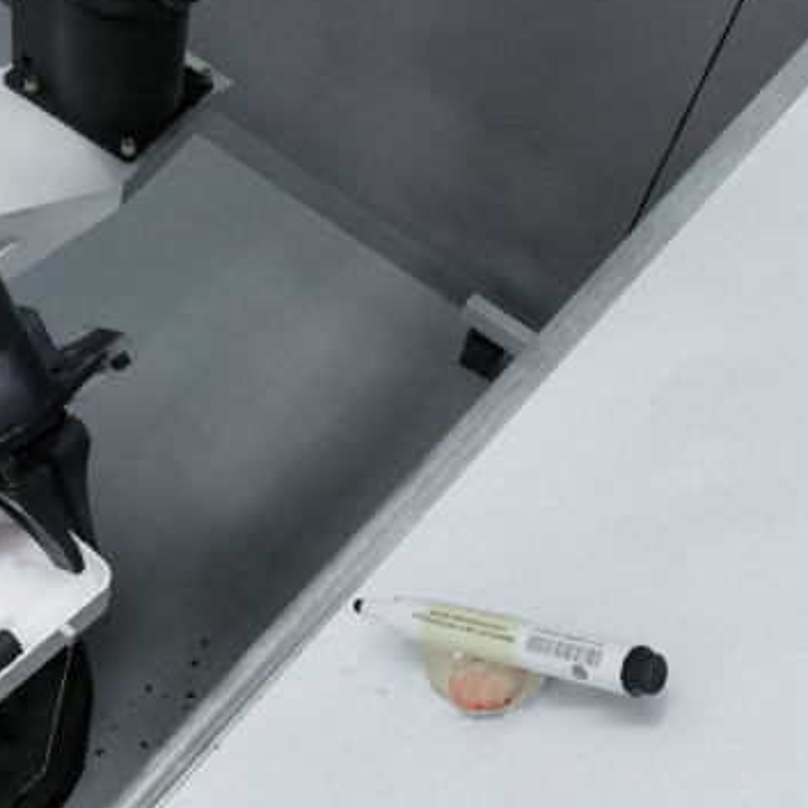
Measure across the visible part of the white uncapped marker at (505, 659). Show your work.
True size ~ 3.5 cm
Edge pixels: (496, 713), (514, 616)
Apparent size = sqrt((514 - 496)**2 + (713 - 616)**2) = 99 px
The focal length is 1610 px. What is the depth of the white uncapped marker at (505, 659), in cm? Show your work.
Distance from the camera = focal length * true size / apparent size = 1610 * 3.5 / 99 = 56.9 cm
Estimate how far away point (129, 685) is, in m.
1.501
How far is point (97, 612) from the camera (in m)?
0.777
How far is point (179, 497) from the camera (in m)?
1.602
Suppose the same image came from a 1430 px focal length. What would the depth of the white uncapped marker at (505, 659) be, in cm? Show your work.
Distance from the camera = focal length * true size / apparent size = 1430 * 3.5 / 99 = 50.6 cm
